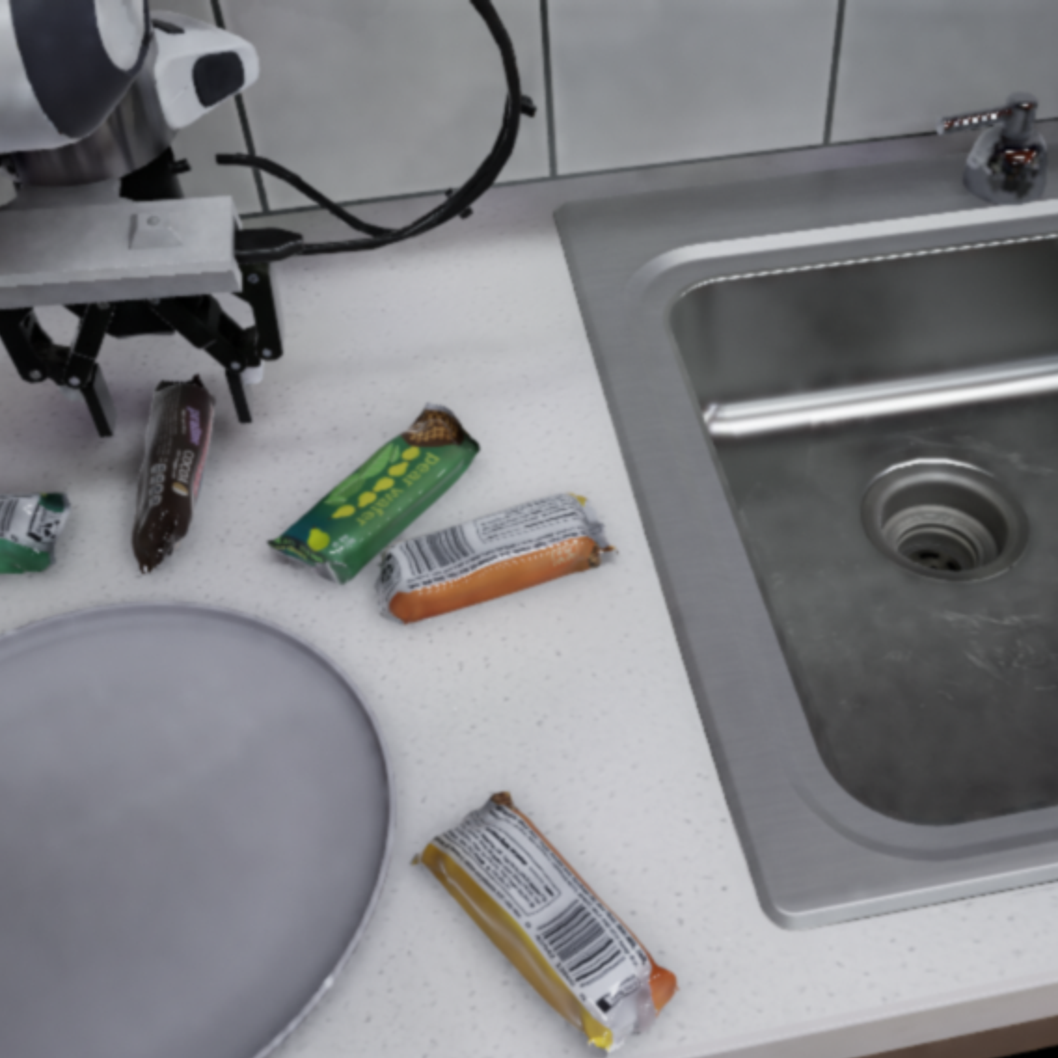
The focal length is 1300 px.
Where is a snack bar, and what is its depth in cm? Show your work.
Location: (483, 872)
Edge pixels: (456, 825), (644, 1031)
Size in pixels = sqrt((644 - 456)**2 + (1031 - 825)**2) = 279 px
Actual size ~ 11.4 cm
Distance from the camera = focal length * actual size / size in pixels = 1300 * 11.4 / 279 = 53.1 cm
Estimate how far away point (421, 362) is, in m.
0.80
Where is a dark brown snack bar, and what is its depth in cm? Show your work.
Location: (159, 479)
Edge pixels: (141, 468), (202, 478)
Size in pixels = sqrt((202 - 141)**2 + (478 - 468)**2) = 62 px
Actual size ~ 3.2 cm
Distance from the camera = focal length * actual size / size in pixels = 1300 * 3.2 / 62 = 67.1 cm
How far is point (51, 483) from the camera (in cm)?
72.7
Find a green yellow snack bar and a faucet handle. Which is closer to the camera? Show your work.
Green yellow snack bar: at (351, 516), depth ~ 67.5 cm
Faucet handle: at (1017, 123), depth ~ 87.0 cm
Compare the depths: 67.5 < 87.0
Closer to the camera: green yellow snack bar
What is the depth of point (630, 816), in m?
0.58
